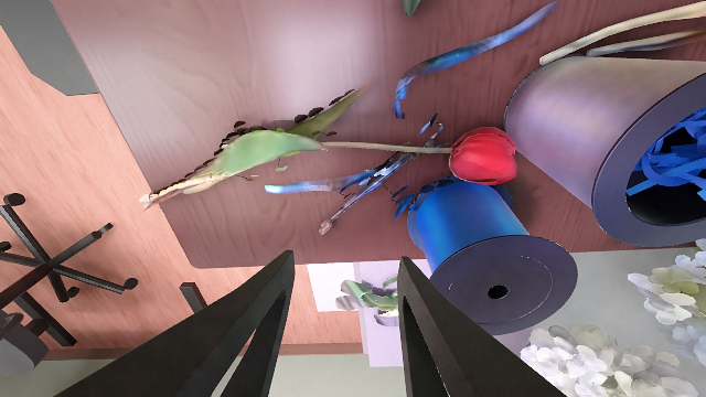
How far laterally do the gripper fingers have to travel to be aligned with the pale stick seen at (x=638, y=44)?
Right 7.2 in
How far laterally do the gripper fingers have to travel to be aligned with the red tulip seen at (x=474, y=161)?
Right 3.3 in
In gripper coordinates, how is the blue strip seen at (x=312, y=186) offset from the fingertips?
Left 1.5 in / down 1.3 in / forward 5.1 in
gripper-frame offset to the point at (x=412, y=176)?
Right 1.9 in / down 0.9 in / forward 5.2 in
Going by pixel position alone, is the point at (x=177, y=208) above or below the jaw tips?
Above
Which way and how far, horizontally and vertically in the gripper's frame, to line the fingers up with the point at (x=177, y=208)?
Left 6.8 in / down 2.4 in
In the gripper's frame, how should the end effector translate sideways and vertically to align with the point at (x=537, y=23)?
Right 4.7 in / up 3.5 in
